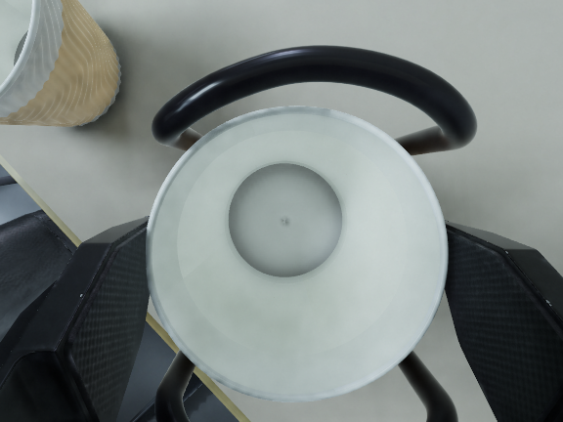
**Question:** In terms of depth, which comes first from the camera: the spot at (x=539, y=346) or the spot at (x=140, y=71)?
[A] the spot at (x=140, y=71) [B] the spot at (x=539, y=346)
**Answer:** B

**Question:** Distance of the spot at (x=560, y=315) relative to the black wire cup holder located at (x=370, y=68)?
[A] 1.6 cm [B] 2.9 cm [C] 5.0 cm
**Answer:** C

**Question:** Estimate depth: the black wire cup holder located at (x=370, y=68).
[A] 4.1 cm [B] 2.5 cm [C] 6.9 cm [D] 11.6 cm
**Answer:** C

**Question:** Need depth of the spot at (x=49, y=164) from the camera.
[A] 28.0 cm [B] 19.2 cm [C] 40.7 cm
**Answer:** B

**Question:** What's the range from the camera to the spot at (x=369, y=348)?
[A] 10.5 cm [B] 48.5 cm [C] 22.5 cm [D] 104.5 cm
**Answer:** A

